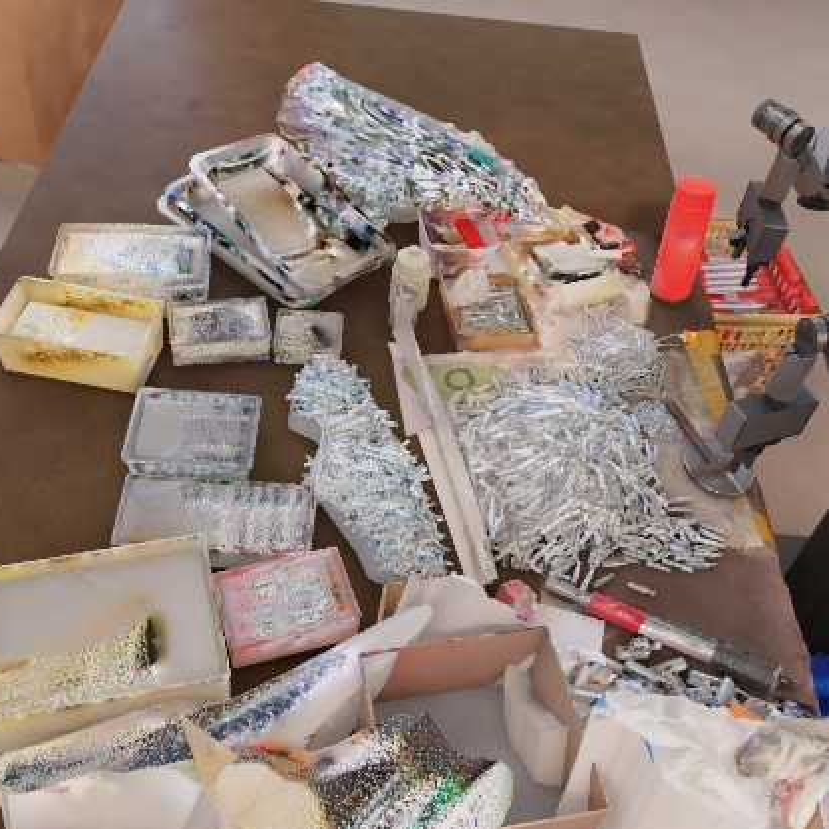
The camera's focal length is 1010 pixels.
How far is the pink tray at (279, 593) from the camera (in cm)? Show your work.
Physical size ≈ 14.4 cm
Opposite edges: (276, 558), (299, 651)
Apparent size = √((299 - 276)² + (651 - 558)²) = 96 px
Distance = focal length × physical size / apparent size = 1010 × 14.4 / 96 = 151.5 cm
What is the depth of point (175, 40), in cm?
269.6
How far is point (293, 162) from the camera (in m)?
2.165
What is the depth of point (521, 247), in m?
2.140
